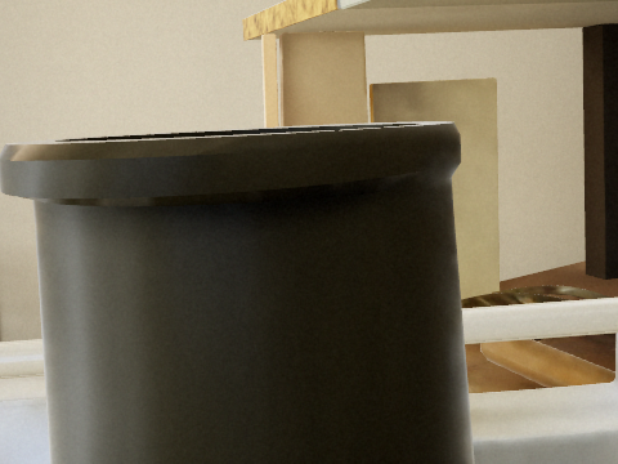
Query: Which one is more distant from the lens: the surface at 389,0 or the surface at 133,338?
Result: surface at 389,0
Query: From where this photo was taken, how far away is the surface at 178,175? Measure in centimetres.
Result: 6.6
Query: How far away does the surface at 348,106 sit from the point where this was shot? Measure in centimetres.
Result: 120.7
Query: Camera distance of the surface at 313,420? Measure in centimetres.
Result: 7.7
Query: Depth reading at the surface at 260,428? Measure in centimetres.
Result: 7.6
